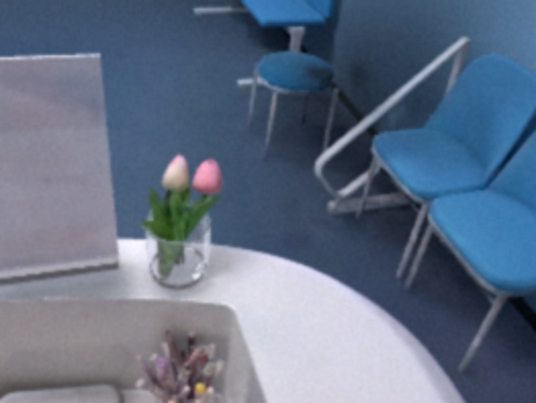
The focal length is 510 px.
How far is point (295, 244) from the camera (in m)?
2.09
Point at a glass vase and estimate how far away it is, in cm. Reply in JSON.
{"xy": [164, 258], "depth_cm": 61.6}
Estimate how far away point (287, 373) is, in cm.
56.8
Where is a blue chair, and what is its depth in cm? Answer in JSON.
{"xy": [532, 234], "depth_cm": 157.3}
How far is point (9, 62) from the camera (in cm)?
48.3
